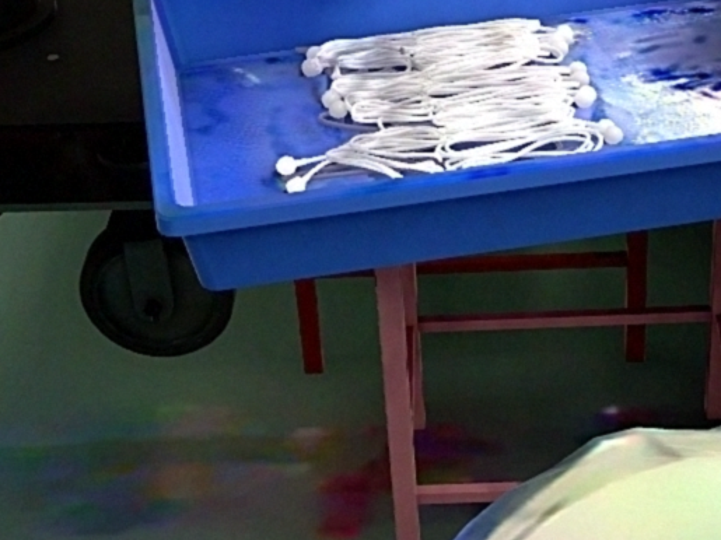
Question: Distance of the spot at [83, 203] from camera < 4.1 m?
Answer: yes

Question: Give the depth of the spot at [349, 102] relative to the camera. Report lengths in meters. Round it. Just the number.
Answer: 1.6

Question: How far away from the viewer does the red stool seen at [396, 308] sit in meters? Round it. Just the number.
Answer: 1.6

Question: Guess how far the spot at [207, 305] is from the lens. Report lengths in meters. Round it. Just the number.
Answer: 2.1

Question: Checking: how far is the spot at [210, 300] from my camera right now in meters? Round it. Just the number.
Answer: 2.1

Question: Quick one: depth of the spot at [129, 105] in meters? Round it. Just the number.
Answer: 1.9

